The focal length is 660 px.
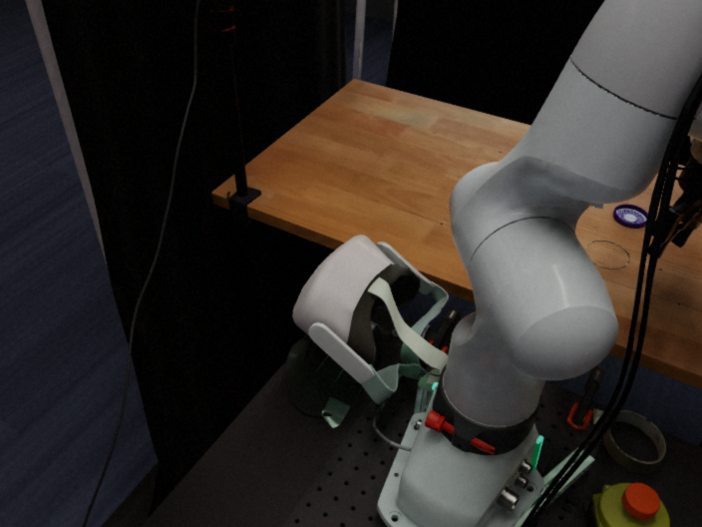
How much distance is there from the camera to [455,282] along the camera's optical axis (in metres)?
1.148

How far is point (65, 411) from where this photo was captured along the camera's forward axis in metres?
1.961

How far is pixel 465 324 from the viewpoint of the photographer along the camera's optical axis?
720 mm

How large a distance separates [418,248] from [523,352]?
66.6cm

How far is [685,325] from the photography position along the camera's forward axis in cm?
108.1

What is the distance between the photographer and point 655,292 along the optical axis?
1.137 meters

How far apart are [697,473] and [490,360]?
1.503 ft

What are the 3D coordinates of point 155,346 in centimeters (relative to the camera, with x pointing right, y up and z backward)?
(-40.3, -17.1, -136.0)

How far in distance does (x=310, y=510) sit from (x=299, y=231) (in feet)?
1.877

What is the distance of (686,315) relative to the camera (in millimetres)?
1098

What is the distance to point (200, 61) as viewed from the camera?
1.235 metres

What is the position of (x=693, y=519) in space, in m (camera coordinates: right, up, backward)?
(0.438, -0.327, -0.850)

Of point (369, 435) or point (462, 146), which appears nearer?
point (369, 435)

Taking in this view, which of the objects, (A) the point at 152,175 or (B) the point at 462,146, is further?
(B) the point at 462,146

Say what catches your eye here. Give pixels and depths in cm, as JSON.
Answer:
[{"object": "white vr headset", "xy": [354, 268], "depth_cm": 86.5}, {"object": "beige tape roll", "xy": [618, 457], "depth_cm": 89.0}]

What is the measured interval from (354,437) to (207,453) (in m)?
0.202

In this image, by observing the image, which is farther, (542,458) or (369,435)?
(369,435)

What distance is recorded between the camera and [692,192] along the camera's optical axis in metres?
0.986
